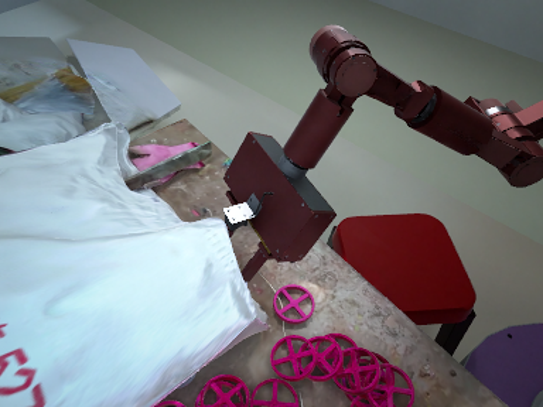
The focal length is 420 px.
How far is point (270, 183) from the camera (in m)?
0.528
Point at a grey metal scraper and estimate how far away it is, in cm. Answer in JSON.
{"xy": [154, 175], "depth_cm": 79.9}
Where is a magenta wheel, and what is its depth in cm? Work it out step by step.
Position in the image: (290, 338)
Edges: (270, 358), (316, 358)
Size in pixels = 316 − 270 = 46 px
Real size ≈ 6.7 cm
Depth = focal length × real size / size in pixels = 420 × 6.7 / 46 = 61.2 cm
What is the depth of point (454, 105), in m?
0.536
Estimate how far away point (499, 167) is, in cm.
62.1
